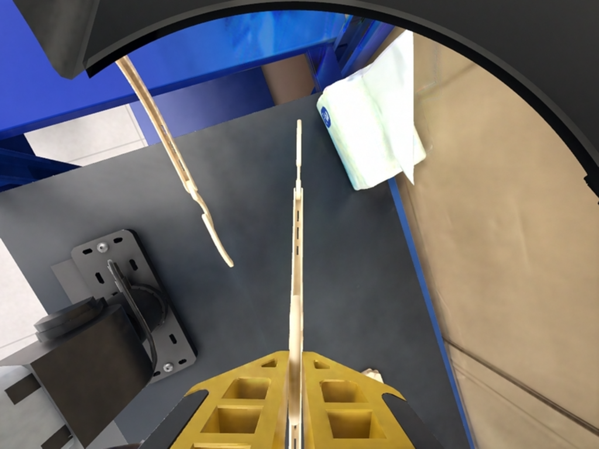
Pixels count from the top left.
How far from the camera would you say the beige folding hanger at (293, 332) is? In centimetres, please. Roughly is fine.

8 cm

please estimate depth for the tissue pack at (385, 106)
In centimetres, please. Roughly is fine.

24 cm

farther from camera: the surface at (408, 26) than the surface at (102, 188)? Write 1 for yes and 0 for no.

0

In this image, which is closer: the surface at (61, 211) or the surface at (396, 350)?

the surface at (61, 211)

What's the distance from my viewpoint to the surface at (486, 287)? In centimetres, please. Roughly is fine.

28 cm

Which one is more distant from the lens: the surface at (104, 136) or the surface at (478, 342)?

the surface at (104, 136)

